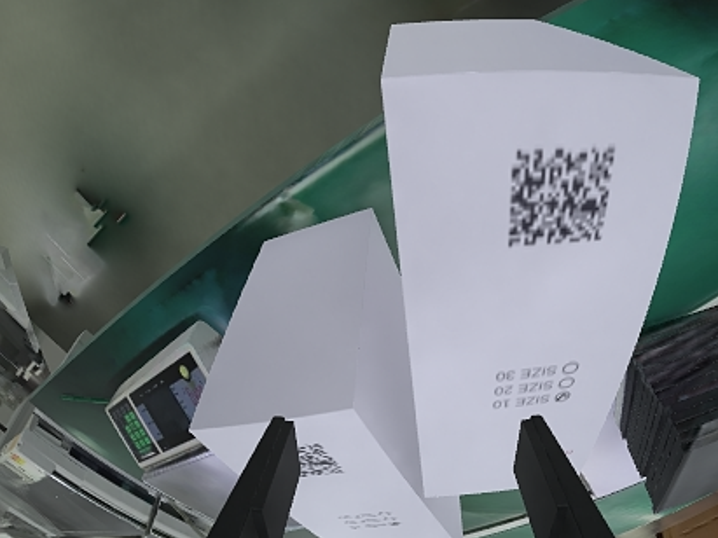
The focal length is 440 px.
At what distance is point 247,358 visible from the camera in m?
0.284

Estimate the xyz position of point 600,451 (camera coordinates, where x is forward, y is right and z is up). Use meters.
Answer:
(0.624, 0.398, -0.316)

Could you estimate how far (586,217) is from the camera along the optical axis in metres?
0.145

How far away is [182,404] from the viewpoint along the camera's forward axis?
48.1cm

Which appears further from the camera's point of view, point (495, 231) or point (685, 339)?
point (685, 339)

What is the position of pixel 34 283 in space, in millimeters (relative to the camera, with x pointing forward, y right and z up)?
(1547, -1399, -82)

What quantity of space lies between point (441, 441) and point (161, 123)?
46.74 inches

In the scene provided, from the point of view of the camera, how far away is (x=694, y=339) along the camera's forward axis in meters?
0.411

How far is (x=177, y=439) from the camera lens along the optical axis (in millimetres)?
502

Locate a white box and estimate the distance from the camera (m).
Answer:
(486,198), 0.144 m

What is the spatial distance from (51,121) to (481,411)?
148.9cm

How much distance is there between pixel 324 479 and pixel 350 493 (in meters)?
0.026

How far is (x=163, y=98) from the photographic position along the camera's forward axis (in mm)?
1078

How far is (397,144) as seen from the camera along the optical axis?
136 millimetres

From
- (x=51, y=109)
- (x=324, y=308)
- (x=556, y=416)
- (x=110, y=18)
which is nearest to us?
(x=556, y=416)

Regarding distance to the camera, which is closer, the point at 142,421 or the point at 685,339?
the point at 685,339

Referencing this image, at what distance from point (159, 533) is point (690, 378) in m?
1.172

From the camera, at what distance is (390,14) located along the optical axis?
3.023ft
